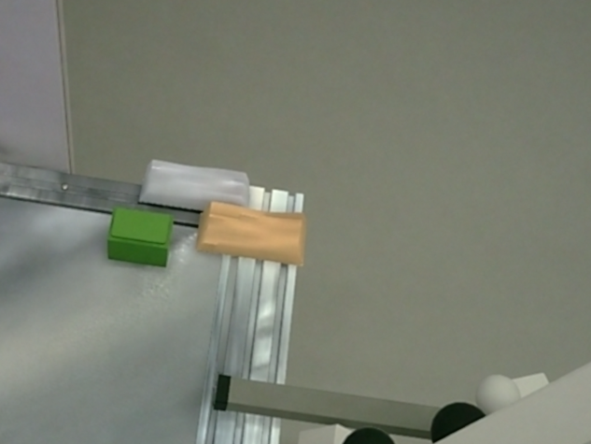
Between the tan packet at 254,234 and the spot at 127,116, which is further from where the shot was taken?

The spot at 127,116.

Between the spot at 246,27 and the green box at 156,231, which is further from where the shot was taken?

The spot at 246,27.

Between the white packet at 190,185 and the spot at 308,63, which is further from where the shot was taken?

The spot at 308,63.

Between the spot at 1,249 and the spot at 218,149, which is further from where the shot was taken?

The spot at 218,149.

